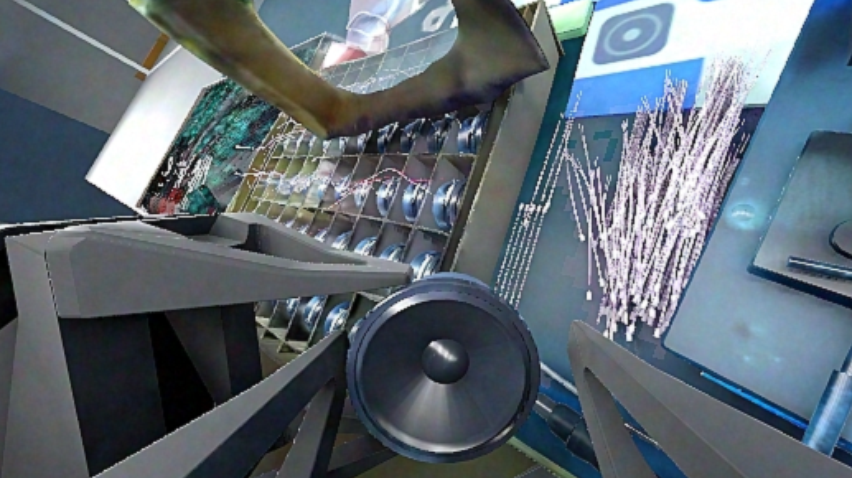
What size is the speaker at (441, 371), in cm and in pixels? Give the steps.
Physical size ≈ 5.9 cm
Opposite edges: (357, 414), (528, 328)
Size in the image = √((528 − 357)² + (414 − 328)²) = 191 px
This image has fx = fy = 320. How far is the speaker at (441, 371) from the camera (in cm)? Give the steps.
Distance = focal length × physical size ÷ size in the image = 320 × 5.9 ÷ 191 = 9.9 cm
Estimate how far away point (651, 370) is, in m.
0.07
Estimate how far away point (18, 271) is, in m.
0.07
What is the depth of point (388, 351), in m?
0.10
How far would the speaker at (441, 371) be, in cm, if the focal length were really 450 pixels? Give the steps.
Distance = focal length × physical size ÷ size in the image = 450 × 5.9 ÷ 191 = 13.9 cm
